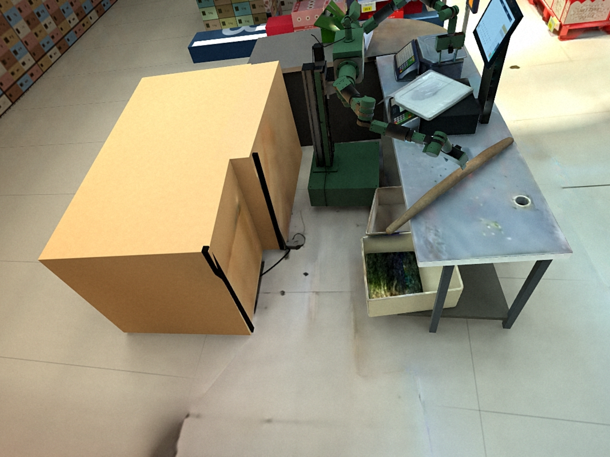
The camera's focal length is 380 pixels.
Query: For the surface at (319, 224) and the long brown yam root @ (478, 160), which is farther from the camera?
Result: surface at (319, 224)
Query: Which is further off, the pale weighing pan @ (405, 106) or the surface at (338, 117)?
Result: surface at (338, 117)
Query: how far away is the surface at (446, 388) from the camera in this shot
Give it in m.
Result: 2.10
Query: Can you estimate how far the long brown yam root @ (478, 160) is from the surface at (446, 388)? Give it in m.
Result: 1.20
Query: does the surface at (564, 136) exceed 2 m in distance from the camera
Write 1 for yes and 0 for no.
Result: 1
